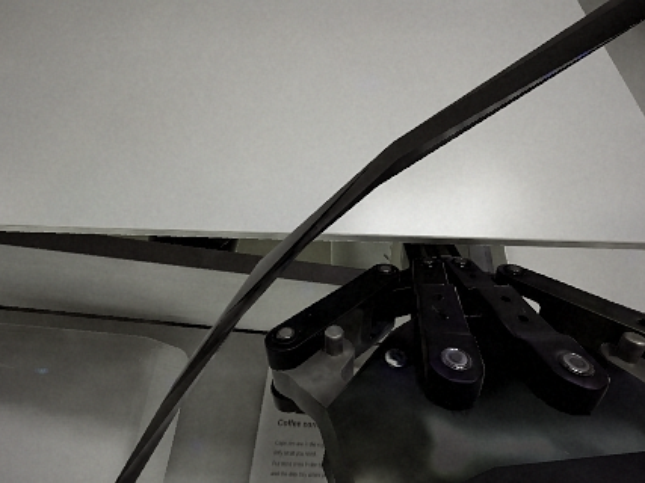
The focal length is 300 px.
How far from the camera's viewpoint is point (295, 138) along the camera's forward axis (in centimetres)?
15.4

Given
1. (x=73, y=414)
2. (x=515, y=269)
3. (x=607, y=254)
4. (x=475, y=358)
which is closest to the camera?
(x=475, y=358)

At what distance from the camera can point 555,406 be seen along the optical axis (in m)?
0.060

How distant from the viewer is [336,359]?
0.084 meters

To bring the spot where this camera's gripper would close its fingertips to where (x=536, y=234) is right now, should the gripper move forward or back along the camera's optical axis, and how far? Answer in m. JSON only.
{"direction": "back", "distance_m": 0.048}

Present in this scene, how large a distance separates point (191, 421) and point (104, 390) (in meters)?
0.146

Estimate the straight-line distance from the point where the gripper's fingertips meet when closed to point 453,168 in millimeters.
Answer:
45

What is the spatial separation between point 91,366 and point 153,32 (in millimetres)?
315

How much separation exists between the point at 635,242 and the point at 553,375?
0.303 ft

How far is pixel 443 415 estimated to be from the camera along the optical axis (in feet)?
0.200

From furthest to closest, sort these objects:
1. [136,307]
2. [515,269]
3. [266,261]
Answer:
[136,307]
[515,269]
[266,261]

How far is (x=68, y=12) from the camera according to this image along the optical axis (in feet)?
0.807

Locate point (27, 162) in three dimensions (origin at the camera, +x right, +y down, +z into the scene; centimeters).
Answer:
(-15.3, -4.2, 16.9)

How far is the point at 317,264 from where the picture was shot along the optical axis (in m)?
0.254

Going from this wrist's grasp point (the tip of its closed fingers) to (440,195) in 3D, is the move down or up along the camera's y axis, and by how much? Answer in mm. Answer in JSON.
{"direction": "up", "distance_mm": 21}

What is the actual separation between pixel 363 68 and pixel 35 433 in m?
0.412

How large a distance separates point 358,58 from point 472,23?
0.264 feet

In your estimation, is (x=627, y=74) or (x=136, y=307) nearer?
(x=136, y=307)

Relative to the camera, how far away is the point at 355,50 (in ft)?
0.604

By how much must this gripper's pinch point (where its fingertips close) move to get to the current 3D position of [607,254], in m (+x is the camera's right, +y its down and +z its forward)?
(0.225, 0.012, 0.107)

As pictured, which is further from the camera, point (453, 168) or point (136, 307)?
point (136, 307)

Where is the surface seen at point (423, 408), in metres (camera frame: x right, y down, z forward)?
(0.022, 0.036, 0.063)

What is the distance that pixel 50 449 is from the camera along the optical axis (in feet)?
0.941

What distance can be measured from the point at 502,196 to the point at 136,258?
0.252 m

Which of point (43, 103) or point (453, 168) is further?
point (43, 103)

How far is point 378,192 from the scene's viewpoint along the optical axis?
132 mm

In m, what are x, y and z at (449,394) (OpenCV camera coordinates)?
(0.027, 0.032, 0.060)
